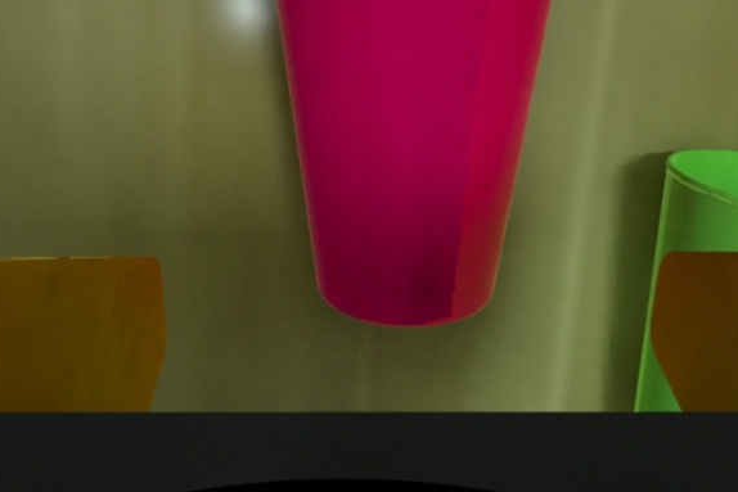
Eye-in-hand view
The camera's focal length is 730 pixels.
Question: What advance is still needed to bring the fingertips level with pixel (340,27), in cm?
Answer: 4.2 centimetres

Question: What's the horizontal offset of pixel (490,168) from the tool tip in this view, in cm?
Answer: Right by 1.9 centimetres

Question: How far do I need to slide sideways to line up with pixel (340,27), in cm?
Answer: Left by 1.0 centimetres

Question: Distance the end effector must still advance to come level with pixel (490,168), in cm?
Answer: 4.6 centimetres

